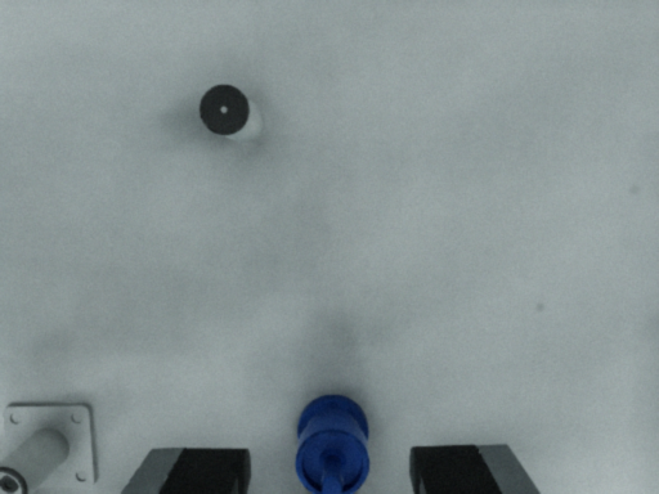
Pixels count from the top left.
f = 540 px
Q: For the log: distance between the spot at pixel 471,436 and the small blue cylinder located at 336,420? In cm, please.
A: Approximately 3.1 centimetres.
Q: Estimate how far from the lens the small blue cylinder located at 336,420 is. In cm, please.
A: Approximately 9.9 centimetres.
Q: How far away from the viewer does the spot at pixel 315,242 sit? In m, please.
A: Approximately 0.106 metres.
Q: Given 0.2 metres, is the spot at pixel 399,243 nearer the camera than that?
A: Yes.
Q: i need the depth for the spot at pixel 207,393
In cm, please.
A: Approximately 11.0 centimetres.
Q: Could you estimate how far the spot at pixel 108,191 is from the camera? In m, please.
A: Approximately 0.105 metres.
